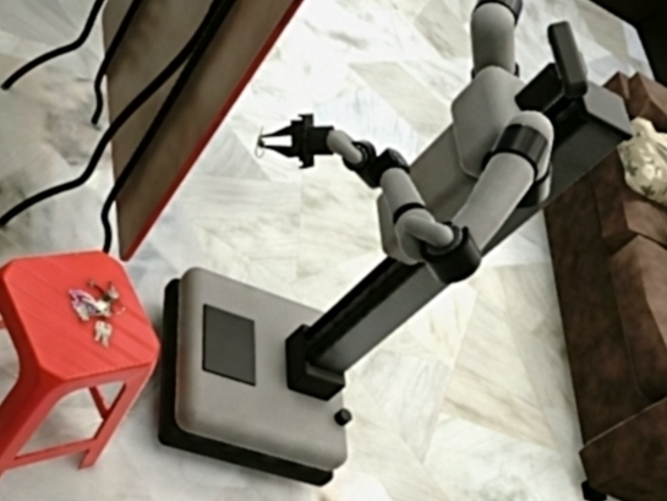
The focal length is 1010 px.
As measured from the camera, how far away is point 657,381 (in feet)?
10.408

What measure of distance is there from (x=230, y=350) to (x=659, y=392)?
57.60 inches

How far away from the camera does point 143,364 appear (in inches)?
77.66

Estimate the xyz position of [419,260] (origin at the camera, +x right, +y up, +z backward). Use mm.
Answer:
(145, -18, -1731)

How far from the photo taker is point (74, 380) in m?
1.859

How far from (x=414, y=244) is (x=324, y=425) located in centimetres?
92.4

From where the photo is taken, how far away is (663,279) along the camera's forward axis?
3.398 meters

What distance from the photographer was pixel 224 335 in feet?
8.117

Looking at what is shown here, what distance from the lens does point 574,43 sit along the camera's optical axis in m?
1.863

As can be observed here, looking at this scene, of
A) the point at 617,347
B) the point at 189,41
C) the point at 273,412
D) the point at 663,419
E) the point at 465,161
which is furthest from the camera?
the point at 617,347

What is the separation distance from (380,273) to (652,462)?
1282 millimetres

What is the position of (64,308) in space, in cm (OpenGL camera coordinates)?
(-52.6, -11.2, -193.5)

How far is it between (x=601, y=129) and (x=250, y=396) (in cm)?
102.4

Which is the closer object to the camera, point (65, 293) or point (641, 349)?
point (65, 293)

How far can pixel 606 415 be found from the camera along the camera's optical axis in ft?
10.916

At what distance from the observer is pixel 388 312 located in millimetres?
2329

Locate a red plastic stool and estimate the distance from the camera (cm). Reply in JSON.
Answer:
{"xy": [47, 284], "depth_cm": 194.4}
